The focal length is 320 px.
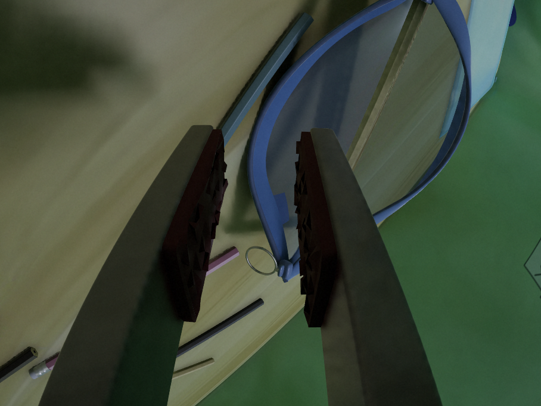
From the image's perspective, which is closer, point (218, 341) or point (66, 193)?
point (66, 193)

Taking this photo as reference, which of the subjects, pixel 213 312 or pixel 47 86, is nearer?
pixel 47 86

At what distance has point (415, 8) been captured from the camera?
12.9 cm

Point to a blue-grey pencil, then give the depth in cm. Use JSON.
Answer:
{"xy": [262, 78], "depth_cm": 15.2}

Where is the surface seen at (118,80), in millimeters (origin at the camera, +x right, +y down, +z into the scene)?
(-62, -49, 112)

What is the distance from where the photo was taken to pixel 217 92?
0.148 m

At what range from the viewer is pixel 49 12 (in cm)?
7.7

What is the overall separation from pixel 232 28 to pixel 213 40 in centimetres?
1.1

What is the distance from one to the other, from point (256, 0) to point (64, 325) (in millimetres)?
217

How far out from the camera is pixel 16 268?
122mm

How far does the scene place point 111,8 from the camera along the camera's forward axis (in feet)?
0.301

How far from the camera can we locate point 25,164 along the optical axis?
0.103m

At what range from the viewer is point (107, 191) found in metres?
0.139

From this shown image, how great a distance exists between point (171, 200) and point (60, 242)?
0.129 m

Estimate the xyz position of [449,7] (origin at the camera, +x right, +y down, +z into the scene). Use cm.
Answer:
(8.3, -9.2, 11.2)

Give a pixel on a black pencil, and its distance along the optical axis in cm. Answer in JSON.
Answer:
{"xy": [4, 369], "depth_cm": 13.8}

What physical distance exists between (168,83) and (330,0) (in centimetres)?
10.3

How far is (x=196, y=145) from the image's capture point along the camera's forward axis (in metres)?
0.061

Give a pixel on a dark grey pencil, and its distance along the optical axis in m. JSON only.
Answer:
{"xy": [207, 334], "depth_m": 0.291}

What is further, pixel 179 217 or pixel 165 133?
pixel 165 133

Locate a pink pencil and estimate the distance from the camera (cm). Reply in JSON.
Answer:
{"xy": [224, 258], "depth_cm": 22.9}

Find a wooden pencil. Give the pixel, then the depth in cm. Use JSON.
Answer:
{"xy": [351, 153], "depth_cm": 20.2}
